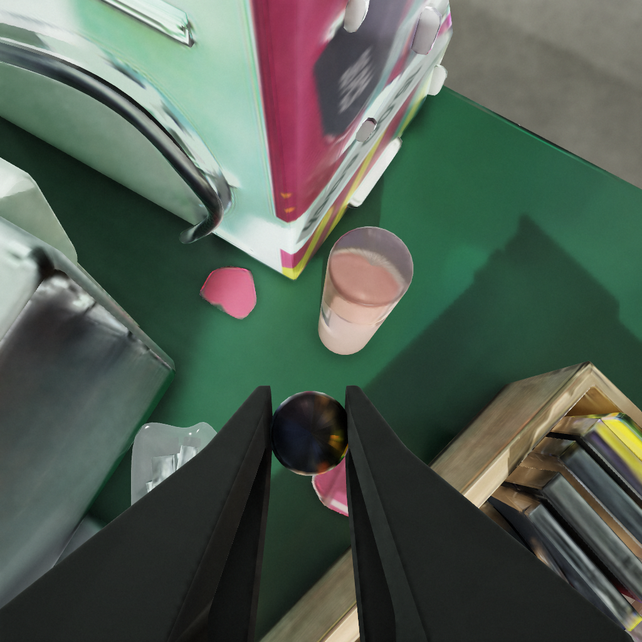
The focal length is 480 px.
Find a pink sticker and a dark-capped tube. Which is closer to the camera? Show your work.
Pink sticker: at (231, 298), depth ≈ 32.5 cm
Dark-capped tube: at (318, 437), depth ≈ 10.7 cm
Compare the depths: 10.7 < 32.5
Closer to the camera: dark-capped tube
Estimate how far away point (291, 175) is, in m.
0.20
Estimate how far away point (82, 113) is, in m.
0.25
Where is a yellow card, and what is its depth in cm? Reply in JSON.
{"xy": [618, 426], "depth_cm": 19.4}
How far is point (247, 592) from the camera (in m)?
0.09
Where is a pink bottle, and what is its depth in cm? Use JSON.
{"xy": [348, 311], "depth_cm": 21.0}
